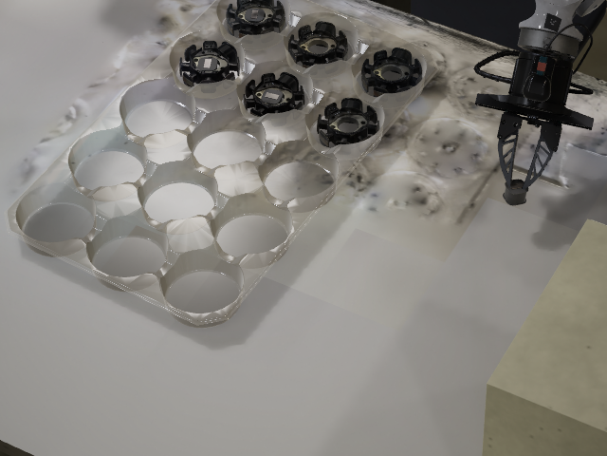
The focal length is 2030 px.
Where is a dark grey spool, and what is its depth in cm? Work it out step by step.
Position in the image: (518, 196)
Edges: (513, 205), (518, 178)
Size in the image = √((518 - 513)² + (205 - 178)²) = 27 px
Actual size ≈ 3.6 cm
Distance = focal length × actual size / size in the image = 2030 × 3.6 / 27 = 270.7 cm
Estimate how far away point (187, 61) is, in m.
2.845
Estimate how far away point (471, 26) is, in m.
3.422
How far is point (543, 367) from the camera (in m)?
2.151
